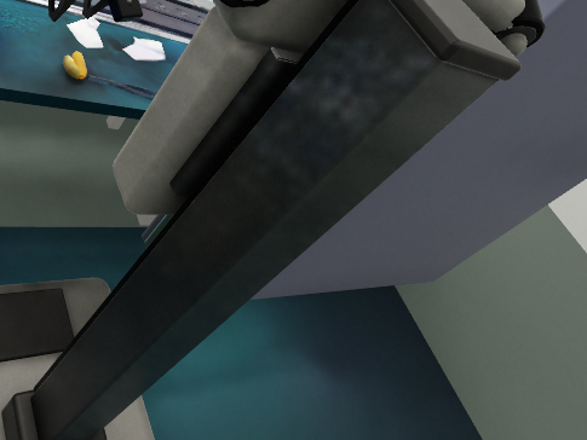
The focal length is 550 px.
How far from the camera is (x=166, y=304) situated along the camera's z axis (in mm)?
675

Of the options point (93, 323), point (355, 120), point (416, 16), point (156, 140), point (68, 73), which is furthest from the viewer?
point (68, 73)

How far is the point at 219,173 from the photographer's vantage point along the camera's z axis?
601mm

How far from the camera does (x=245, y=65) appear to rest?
0.54 metres

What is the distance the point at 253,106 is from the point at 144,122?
15.7 cm

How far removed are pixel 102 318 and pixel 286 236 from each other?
0.36m

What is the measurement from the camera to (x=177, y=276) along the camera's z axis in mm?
658

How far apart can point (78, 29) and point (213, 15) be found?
529 mm

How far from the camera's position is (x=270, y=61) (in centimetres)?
53.0

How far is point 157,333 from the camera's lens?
0.69 metres

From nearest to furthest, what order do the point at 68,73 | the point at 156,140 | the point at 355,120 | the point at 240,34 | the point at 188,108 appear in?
the point at 355,120 → the point at 240,34 → the point at 188,108 → the point at 156,140 → the point at 68,73

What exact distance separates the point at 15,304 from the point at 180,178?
0.73 m

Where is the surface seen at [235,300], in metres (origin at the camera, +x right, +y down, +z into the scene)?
(-0.074, 0.099, 0.693)

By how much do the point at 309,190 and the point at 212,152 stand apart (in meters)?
0.15

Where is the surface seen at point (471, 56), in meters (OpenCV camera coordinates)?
(0.131, -0.124, 0.429)

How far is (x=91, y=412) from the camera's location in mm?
863

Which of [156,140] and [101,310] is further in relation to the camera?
[101,310]

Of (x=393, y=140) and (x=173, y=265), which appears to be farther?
(x=173, y=265)

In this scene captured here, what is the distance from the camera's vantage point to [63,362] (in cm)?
88.4

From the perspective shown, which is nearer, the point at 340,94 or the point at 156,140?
the point at 340,94

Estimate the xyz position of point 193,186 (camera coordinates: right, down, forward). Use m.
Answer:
(-0.121, -0.039, 0.651)

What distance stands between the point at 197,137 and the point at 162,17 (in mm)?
666

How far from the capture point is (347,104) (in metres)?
0.48
